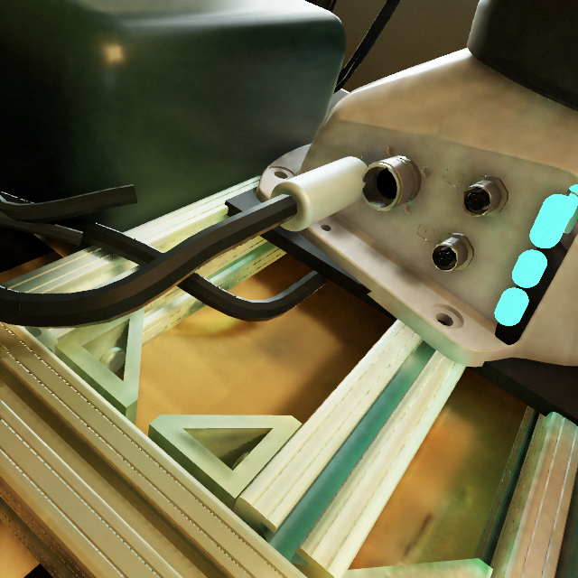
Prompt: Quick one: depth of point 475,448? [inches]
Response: ~9.4in

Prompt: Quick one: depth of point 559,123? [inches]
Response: ~7.7in

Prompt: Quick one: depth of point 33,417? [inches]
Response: ~6.6in

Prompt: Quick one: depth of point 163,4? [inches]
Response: ~9.0in

